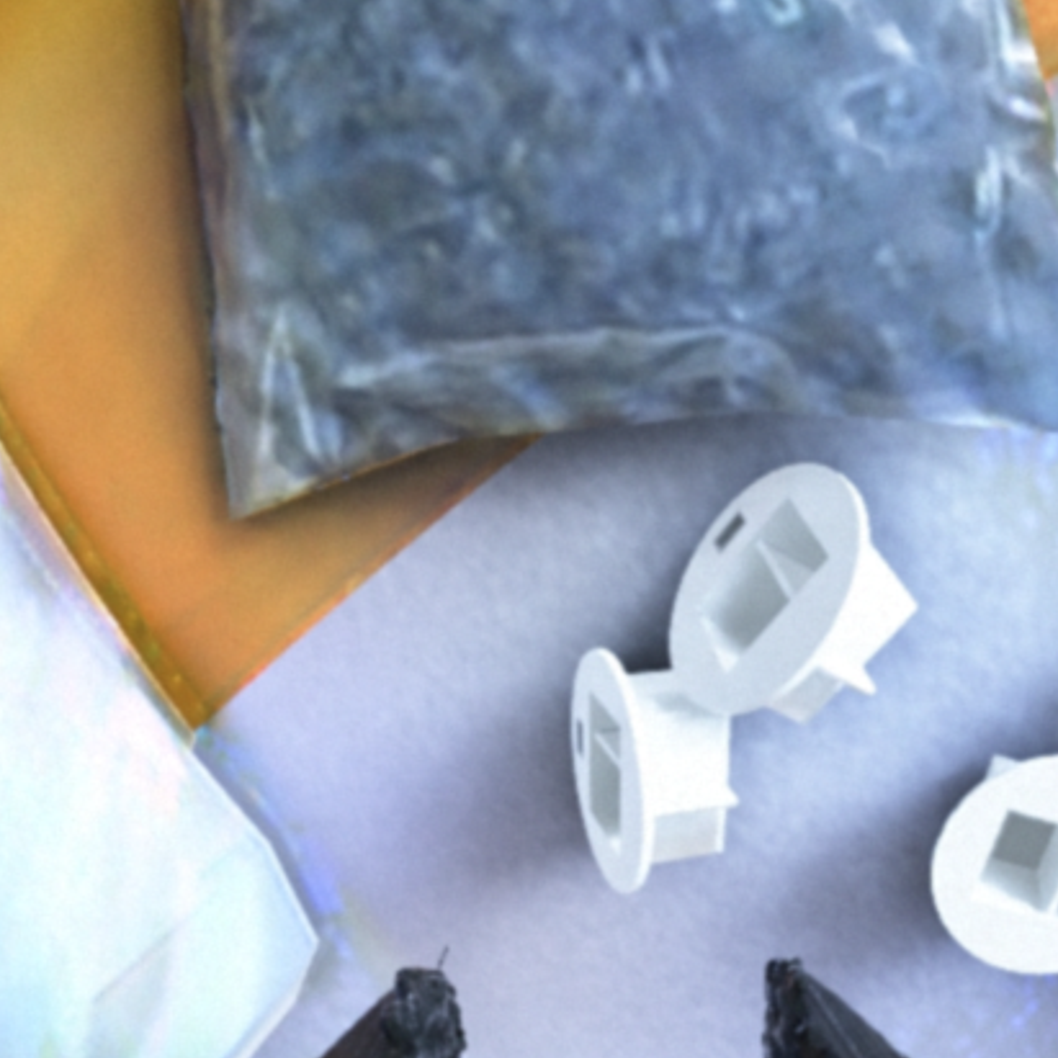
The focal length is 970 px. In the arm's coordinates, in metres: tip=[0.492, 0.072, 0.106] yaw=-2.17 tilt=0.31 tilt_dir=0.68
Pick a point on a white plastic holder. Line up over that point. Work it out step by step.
White plastic holder: at (652, 742)
Spot straight below the gripper: (704, 800)
Error right in the image ≈ -0.003 m
Error up in the image ≈ 0.019 m
Image right, in the arm's axes = (cos(yaw), sin(yaw)) = (cos(-2.17), sin(-2.17)) = (-0.564, -0.826)
Image up, in the arm's axes = (-sin(yaw), cos(yaw)) = (0.826, -0.564)
Move = error right × image right + error up × image up = -0.003 × (-0.564, -0.826) + 0.019 × (0.826, -0.564) = (0.017, -0.008) m
Goal = tip + move = (0.492, 0.072) + (0.017, -0.008) = (0.509, 0.064) m
Distance to move = √(0.017² + (-0.008)²) = 0.019 m
Lined up before moving (within 0.02 m)? 0.019 < 0.02, so yes
